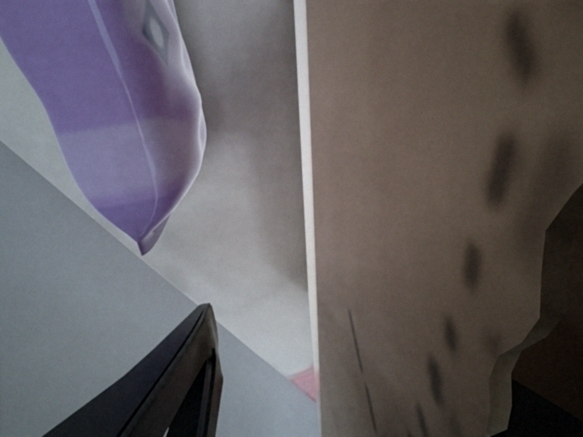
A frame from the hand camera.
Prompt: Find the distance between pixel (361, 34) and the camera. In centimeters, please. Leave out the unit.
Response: 4.1

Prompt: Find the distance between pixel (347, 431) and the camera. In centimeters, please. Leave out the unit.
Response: 7.9

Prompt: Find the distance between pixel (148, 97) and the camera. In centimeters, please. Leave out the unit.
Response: 10.6

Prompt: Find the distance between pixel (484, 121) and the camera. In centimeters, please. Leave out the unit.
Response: 2.4

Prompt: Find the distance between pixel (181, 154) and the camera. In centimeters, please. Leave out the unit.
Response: 12.3

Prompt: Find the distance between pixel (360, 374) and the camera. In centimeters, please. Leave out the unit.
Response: 6.2

